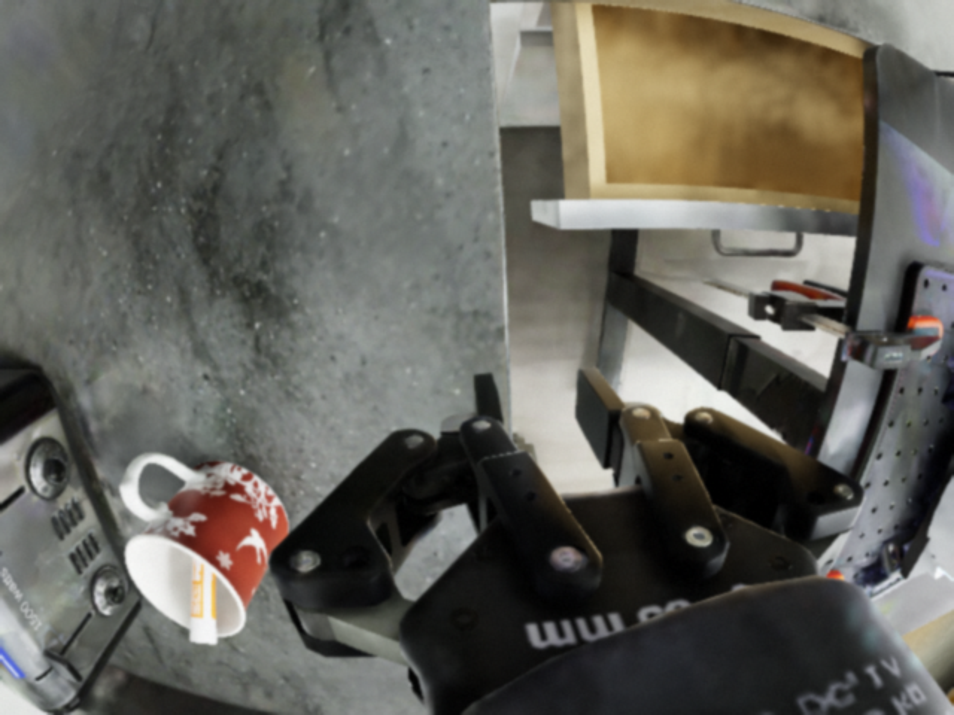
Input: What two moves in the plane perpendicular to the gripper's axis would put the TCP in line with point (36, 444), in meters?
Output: left: 0.370 meters and down: 0.080 meters
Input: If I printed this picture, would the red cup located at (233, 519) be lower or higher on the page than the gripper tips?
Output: lower
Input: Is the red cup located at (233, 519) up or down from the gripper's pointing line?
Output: down
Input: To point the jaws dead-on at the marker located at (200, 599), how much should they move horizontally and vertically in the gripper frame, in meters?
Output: left: 0.204 meters and down: 0.162 meters
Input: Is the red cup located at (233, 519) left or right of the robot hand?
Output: left
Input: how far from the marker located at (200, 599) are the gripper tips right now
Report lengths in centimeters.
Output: around 26.2 centimeters
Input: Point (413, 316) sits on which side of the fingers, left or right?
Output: left
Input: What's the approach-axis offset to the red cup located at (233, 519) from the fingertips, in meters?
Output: around 0.061 meters
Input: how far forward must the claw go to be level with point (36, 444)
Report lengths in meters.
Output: around 0.074 meters
